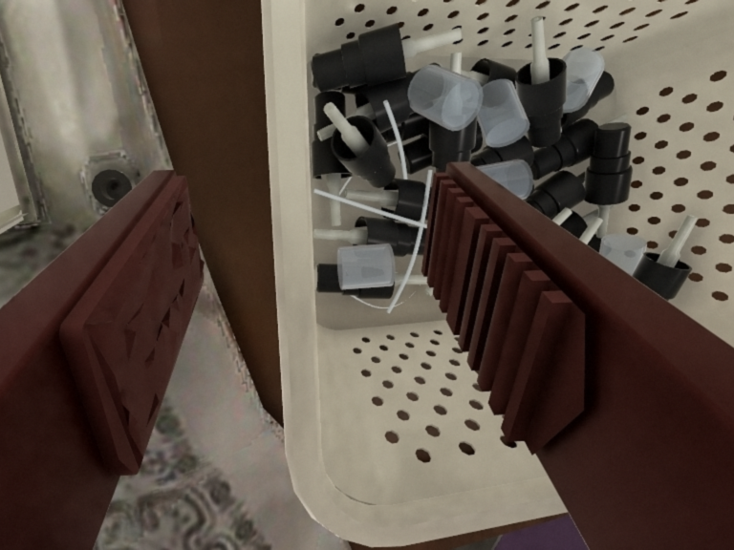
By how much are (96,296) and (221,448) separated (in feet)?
0.506

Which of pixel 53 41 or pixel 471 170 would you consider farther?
pixel 53 41

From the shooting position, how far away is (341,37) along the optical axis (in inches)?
6.45

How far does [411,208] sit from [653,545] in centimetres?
15.2

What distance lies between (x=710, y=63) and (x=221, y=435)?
0.247m

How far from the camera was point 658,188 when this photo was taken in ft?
0.685

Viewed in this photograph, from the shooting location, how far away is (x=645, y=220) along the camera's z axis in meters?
0.214

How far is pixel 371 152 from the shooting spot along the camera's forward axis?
0.497 ft

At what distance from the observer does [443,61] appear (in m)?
0.190

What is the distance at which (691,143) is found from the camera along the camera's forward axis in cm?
19.6

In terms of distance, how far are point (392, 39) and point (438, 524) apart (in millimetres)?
142

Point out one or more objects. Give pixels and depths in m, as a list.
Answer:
- translucent cap (498, 99): 0.174 m
- black pump (389, 51): 0.146 m

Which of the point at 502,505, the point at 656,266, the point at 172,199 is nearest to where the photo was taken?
the point at 172,199

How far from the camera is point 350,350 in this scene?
0.571ft

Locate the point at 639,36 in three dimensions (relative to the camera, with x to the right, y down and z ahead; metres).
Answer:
(0.111, -0.098, 0.190)

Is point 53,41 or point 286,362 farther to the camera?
point 53,41

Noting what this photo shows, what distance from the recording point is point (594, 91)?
0.660 ft

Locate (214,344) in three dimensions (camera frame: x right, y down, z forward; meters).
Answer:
(-0.061, 0.028, 0.166)
